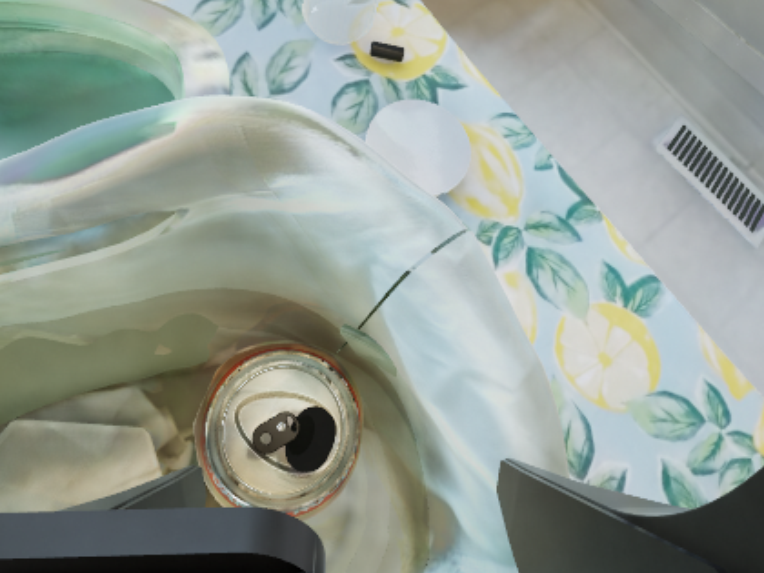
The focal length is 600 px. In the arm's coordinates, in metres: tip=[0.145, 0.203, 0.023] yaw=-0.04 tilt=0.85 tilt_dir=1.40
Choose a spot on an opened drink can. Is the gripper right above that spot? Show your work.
Opened drink can: pixel (284, 412)
Where the gripper would land: (325, 468)
Error right in the image: about -0.015 m
Error up in the image: about 0.018 m
Image right, in the arm's axes = (cos(yaw), sin(yaw)) = (cos(-0.04), sin(-0.04)) = (0.999, -0.040)
Image up, in the arm's axes = (-sin(yaw), cos(yaw)) = (0.040, 0.999)
Move = error right * image right + error up * image up = -0.015 * (0.999, -0.040) + 0.018 * (0.040, 0.999) = (-0.014, 0.019) m
New position = tip + move = (0.145, 0.203) + (-0.014, 0.019) = (0.131, 0.222) m
Distance to move = sqrt((-0.014)^2 + 0.019^2) = 0.024 m
Lined up (within 0.02 m)? 0.024 >= 0.02, so no
